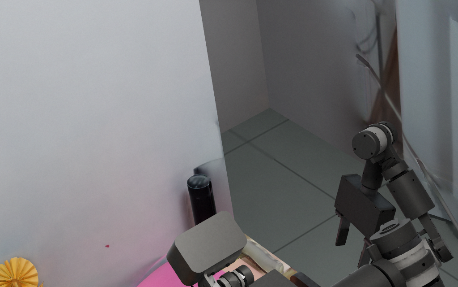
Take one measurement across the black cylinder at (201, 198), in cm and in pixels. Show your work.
True size ≈ 5.8 cm
Edges: (190, 201), (213, 196)
Size in pixels = sqrt((213 - 190)^2 + (201 - 196)^2) = 24 px
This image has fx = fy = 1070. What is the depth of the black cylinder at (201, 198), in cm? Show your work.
Depth = focal length * true size / size in pixels = 1070 * 5.8 / 24 = 258.6 cm
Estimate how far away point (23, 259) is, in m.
2.38
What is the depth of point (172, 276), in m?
2.60
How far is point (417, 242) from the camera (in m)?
1.94
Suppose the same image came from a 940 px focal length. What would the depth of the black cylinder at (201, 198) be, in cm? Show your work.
Depth = focal length * true size / size in pixels = 940 * 5.8 / 24 = 227.2 cm
